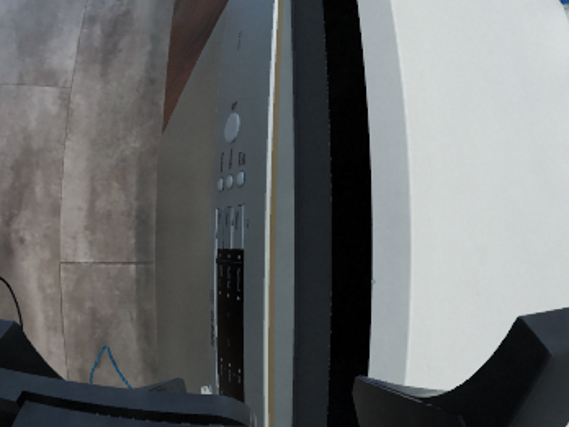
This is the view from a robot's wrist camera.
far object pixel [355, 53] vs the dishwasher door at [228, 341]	pixel [355, 53]
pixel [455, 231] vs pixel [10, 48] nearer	pixel [455, 231]
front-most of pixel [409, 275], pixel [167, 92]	pixel [409, 275]
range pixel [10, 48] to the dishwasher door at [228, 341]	1.012 m
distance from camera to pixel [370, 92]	0.259 m
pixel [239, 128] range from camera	0.266 m
